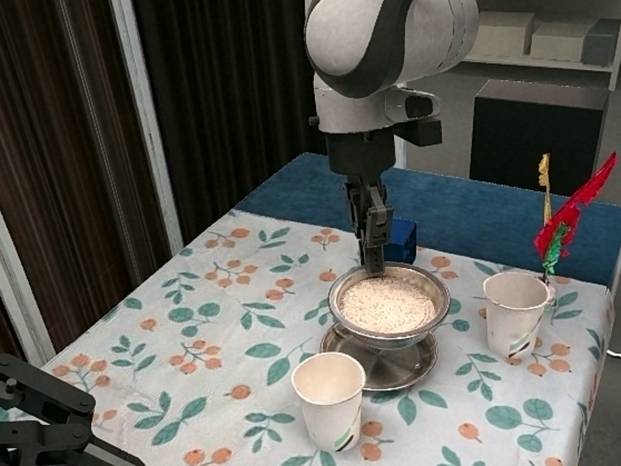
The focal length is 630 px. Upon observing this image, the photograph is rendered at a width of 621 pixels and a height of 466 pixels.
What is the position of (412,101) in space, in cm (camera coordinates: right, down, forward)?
(10.7, -13.8, 66.0)

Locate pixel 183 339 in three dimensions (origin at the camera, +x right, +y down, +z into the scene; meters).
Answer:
(-0.163, 0.137, 0.802)

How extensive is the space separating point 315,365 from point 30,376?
0.352 metres

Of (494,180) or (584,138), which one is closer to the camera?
(584,138)

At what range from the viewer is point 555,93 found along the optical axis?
2.224m

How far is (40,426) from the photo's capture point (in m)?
0.316

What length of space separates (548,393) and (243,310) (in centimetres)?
39.0

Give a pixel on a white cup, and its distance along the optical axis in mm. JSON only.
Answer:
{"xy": [518, 315], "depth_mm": 690}

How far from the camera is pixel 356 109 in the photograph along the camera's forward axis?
0.642 metres

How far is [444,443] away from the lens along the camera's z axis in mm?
638

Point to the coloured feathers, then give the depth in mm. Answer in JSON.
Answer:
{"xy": [548, 245], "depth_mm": 769}

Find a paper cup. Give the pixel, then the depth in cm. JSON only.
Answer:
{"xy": [323, 382], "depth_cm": 65.9}

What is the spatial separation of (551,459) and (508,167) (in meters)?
1.856

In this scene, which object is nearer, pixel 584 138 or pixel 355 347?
pixel 355 347

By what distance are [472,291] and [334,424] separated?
0.319 metres

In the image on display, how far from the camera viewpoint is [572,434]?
0.640 m

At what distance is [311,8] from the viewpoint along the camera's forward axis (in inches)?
20.81

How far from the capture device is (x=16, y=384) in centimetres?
33.0

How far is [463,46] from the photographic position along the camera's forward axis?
0.582 meters

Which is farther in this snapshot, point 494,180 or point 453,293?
point 494,180
